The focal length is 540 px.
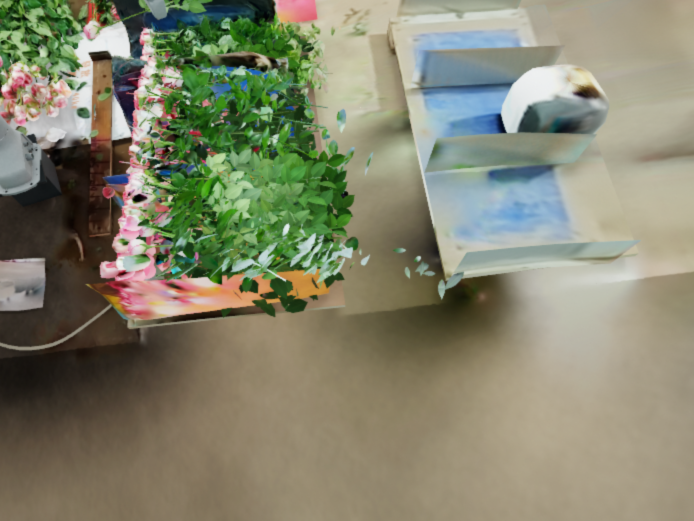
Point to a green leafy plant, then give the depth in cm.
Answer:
(344, 204), 152.3 cm

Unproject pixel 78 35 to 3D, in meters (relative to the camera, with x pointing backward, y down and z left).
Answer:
(-2.231, -0.949, 1.134)

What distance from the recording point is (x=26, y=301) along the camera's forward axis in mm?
1772

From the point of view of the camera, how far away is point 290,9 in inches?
93.01

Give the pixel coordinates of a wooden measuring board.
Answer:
(101, 149)

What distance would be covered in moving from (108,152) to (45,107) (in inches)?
11.40

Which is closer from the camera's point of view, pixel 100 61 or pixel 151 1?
pixel 151 1

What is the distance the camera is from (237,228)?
4.738 feet

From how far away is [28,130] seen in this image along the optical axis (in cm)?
203.7

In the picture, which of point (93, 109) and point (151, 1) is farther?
point (93, 109)

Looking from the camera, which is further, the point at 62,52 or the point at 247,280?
the point at 62,52

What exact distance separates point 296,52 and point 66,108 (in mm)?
935

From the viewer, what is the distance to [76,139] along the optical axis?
80.09 inches

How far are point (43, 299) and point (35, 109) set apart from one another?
744 millimetres

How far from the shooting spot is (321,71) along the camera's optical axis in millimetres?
2105

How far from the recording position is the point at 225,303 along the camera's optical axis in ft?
5.25

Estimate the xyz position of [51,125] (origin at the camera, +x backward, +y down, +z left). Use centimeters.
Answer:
(-205.2, -52.5, 115.0)

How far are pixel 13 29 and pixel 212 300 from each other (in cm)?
144.2

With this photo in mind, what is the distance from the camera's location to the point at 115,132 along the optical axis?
2058mm
